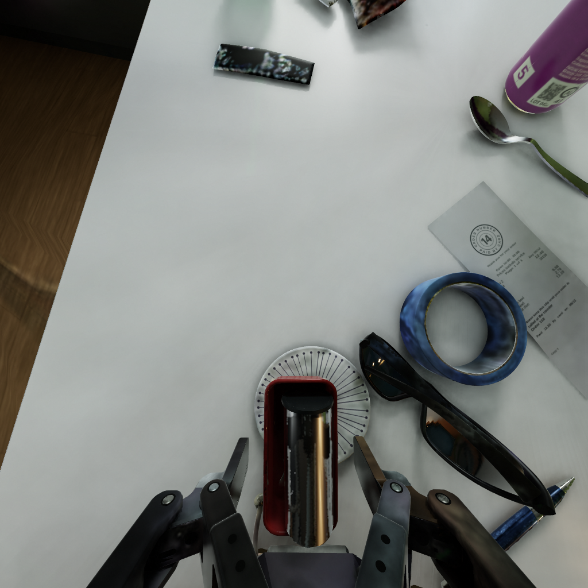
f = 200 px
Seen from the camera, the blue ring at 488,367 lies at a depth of 17 cm.
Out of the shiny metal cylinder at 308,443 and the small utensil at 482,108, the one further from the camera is the small utensil.
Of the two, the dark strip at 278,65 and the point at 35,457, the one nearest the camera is the point at 35,457.
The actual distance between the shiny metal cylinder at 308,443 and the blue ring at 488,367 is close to 17 cm.
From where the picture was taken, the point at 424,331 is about 17 cm away.
